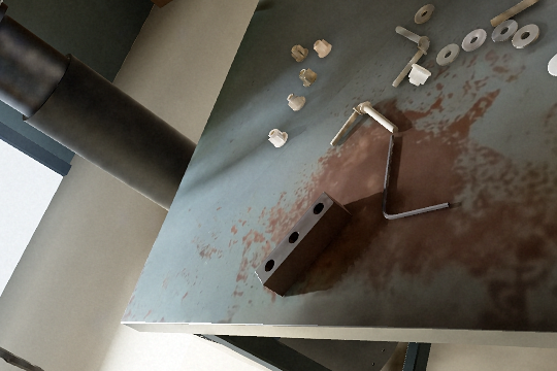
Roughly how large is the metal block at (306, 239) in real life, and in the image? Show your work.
Physical size: about 12.1 cm
Endpoints: (265, 287), (339, 202)
Size in pixels = sqrt((339 - 265)^2 + (287 - 202)^2) = 113 px
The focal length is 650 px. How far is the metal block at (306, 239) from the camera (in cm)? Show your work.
Depth = focal length * physical size / size in pixels = 650 * 12.1 / 113 = 69.6 cm
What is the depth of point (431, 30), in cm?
77.9
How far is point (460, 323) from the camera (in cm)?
53.1
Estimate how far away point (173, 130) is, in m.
1.37
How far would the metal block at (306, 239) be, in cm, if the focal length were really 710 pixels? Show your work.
Depth = focal length * physical size / size in pixels = 710 * 12.1 / 113 = 76.0 cm
